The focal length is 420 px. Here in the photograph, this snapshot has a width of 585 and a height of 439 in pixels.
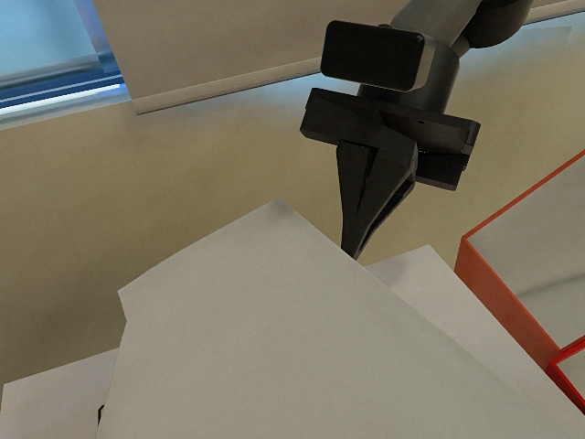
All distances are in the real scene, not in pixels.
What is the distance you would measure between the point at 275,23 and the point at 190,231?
1.529 feet

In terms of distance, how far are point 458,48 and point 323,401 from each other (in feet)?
0.776

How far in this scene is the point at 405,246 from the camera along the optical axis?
3.777 feet

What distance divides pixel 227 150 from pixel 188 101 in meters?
0.140

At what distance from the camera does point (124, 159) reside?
2.522 ft

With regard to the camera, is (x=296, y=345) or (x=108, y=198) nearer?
(x=296, y=345)

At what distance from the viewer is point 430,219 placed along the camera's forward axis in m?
1.112

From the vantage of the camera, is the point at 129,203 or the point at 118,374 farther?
the point at 129,203

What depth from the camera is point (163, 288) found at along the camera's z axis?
0.211m

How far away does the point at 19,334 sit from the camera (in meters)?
0.965

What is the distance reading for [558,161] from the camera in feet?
3.629

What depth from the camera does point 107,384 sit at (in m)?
0.300

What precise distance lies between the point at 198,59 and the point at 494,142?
72.2 centimetres

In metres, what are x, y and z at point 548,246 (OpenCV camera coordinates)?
(0.252, 0.027, 0.409)

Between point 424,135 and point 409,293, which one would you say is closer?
point 424,135

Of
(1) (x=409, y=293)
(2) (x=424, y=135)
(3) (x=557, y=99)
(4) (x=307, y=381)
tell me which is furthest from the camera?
(3) (x=557, y=99)

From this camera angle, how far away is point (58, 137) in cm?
71.2

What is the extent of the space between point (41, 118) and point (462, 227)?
40.61 inches

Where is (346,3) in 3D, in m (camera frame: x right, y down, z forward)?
(0.088, -0.351, 0.674)

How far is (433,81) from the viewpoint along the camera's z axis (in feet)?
0.803

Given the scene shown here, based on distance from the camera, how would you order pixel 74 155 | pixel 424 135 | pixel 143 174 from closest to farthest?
1. pixel 424 135
2. pixel 74 155
3. pixel 143 174

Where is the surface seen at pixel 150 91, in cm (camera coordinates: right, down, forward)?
(-23.3, -21.0, 68.0)

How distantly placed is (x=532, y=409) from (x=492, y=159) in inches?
39.49
